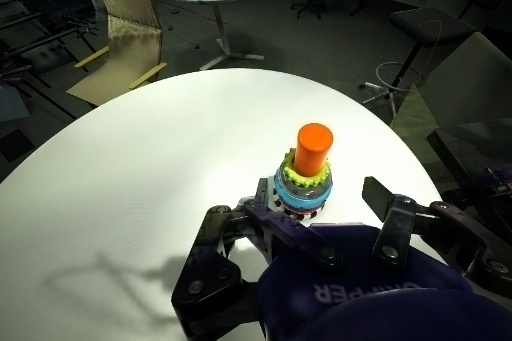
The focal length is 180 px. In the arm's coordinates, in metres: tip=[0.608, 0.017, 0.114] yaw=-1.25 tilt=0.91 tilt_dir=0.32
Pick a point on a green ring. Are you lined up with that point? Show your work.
Green ring: pixel (291, 155)
Going straight down, the gripper lands at: (295, 224)
Offset right in the image ≈ -0.013 m
Offset up in the image ≈ 0.068 m
Image right, in the arm's axes = (cos(yaw), sin(yaw)) = (cos(-1.25), sin(-1.25)) = (0.315, -0.949)
Image up, in the arm's axes = (-sin(yaw), cos(yaw)) = (0.949, 0.315)
Move = offset right × image right + offset up × image up = -0.013 × (0.315, -0.949) + 0.068 × (0.949, 0.315) = (0.060, 0.034) m
New position = tip + move = (0.608, 0.017) + (0.060, 0.034) = (0.668, 0.051) m
Distance to move = √(0.060² + 0.034²) = 0.069 m
Lined up (within 0.02 m)? 0.069 ≥ 0.02, so no
